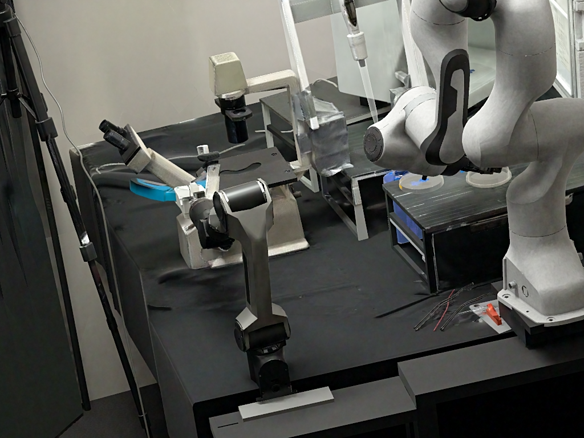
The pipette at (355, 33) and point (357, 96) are 0.4 metres apart.
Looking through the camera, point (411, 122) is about 4.0 metres away.
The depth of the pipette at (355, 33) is 4.3 metres.
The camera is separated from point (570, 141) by 3.8 metres.
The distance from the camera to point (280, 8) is 4.3 metres.
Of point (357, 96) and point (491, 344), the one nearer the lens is point (491, 344).
